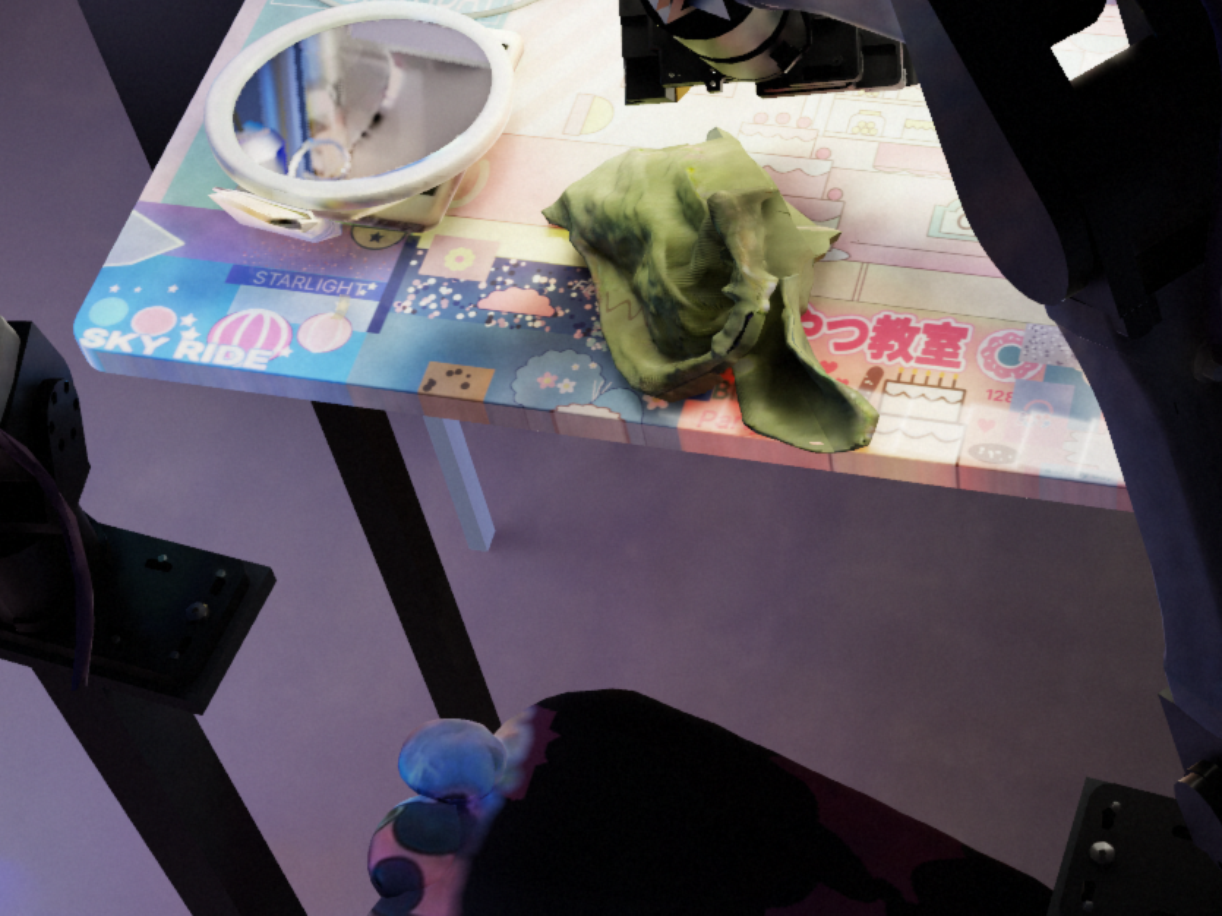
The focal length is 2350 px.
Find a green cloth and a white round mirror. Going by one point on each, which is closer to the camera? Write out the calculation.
Green cloth: pixel (739, 268), depth ≈ 116.8 cm
White round mirror: pixel (294, 98), depth ≈ 130.8 cm
Depths: 116.8 < 130.8
Closer to the camera: green cloth
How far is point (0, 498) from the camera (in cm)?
110.1
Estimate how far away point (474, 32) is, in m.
1.34
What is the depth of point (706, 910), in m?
1.28
